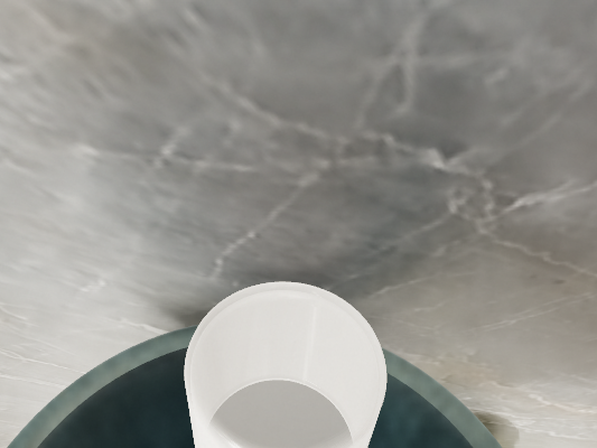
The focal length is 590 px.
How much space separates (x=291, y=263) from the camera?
0.256 feet

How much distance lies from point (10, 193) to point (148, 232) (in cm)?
1.6

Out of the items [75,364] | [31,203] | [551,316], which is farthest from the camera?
[75,364]

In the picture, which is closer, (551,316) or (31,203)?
(31,203)

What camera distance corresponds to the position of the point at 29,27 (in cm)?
4.2

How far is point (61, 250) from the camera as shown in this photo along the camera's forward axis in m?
0.076

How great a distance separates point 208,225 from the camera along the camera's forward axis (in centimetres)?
6.9

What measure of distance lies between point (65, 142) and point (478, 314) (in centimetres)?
6.8

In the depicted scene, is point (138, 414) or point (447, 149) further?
point (138, 414)

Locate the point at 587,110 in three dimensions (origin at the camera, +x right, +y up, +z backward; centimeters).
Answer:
(2.4, 0.9, -4.9)

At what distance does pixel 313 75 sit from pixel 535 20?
0.053 ft

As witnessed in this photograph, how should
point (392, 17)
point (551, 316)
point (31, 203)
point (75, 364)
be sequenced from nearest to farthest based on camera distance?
point (392, 17) → point (31, 203) → point (551, 316) → point (75, 364)

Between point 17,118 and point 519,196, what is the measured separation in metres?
0.049

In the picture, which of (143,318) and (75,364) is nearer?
(143,318)

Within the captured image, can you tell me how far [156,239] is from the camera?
7.2cm

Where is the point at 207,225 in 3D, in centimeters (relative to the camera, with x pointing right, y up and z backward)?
(-1.1, 0.0, -6.9)

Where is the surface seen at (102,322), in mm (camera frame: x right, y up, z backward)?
(-35, -17, -102)

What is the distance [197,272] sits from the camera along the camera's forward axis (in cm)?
8.1

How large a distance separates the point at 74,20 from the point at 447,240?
0.048m

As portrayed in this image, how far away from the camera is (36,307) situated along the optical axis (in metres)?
0.096

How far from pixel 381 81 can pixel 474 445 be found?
0.191 ft

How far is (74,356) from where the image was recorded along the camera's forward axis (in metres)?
0.124

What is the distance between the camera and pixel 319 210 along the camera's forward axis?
0.065 metres
